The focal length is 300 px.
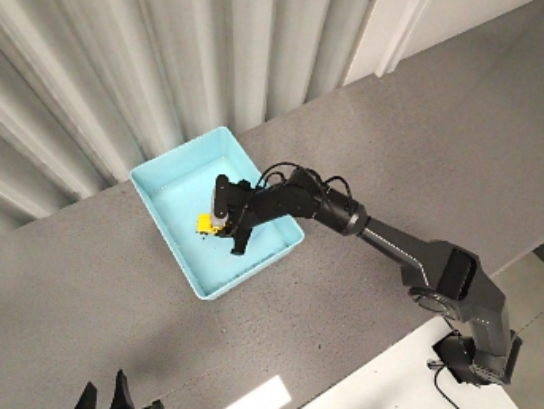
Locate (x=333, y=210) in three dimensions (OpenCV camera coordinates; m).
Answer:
(0.087, 0.013, 0.451)

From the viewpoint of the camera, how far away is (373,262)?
2.254ft

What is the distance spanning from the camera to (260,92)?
74.1cm

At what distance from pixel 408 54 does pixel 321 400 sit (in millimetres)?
987

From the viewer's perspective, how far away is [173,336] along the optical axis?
0.571 metres

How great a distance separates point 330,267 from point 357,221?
253mm

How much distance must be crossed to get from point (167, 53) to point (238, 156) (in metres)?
0.248

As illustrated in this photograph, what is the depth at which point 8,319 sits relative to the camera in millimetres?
551

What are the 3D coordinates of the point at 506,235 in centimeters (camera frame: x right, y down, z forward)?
(54.7, 8.2, 75.1)

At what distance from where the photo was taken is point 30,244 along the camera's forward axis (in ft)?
2.048

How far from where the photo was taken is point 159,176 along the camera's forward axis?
681 millimetres

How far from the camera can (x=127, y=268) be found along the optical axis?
2.044 feet

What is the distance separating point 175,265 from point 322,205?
0.368m

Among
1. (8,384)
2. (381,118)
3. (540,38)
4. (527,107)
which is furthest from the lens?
(540,38)

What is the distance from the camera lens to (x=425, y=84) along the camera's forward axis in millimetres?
946

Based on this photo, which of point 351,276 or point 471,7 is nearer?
point 351,276

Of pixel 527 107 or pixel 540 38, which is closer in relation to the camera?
pixel 527 107

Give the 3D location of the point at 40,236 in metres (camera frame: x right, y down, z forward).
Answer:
(-0.530, 0.077, 0.634)

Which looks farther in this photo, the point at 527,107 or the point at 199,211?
the point at 527,107

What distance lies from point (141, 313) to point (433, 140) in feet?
2.773

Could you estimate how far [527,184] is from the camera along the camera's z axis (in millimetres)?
822

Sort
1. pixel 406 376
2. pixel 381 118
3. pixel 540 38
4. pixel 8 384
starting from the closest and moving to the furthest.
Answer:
pixel 8 384, pixel 406 376, pixel 381 118, pixel 540 38

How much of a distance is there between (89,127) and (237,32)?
13.49 inches
